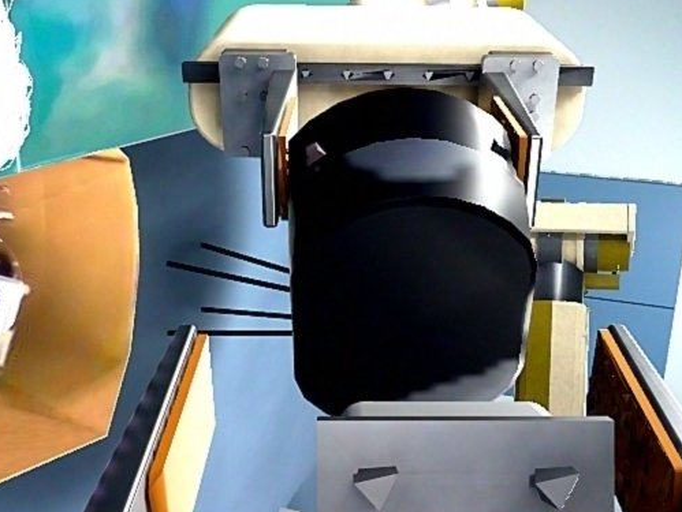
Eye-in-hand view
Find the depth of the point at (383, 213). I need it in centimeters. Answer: 19.9 cm
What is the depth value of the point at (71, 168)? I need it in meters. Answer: 1.681 m
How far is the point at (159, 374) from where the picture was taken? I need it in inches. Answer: 6.4 in
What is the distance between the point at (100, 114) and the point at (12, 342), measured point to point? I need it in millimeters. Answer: 933 mm
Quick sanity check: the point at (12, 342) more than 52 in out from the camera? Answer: yes
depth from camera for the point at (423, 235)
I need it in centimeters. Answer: 20.2 cm
